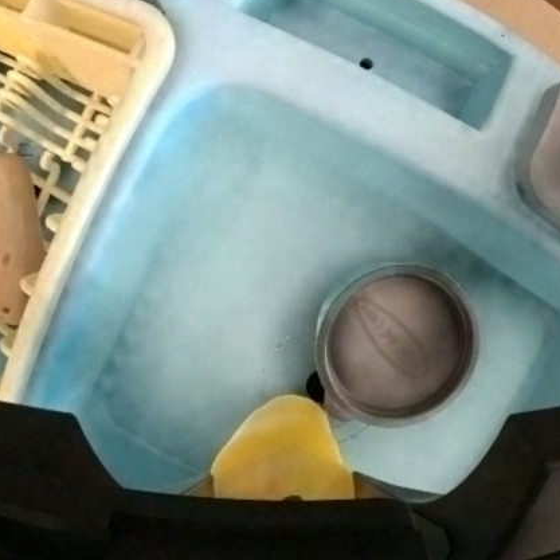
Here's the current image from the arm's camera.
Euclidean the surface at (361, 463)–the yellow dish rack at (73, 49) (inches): 8.7
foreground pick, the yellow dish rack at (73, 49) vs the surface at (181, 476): yellow dish rack at (73, 49)
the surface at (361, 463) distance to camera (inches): 8.0
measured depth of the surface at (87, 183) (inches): 5.0
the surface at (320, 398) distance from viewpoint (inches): 8.9
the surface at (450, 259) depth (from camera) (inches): 7.5
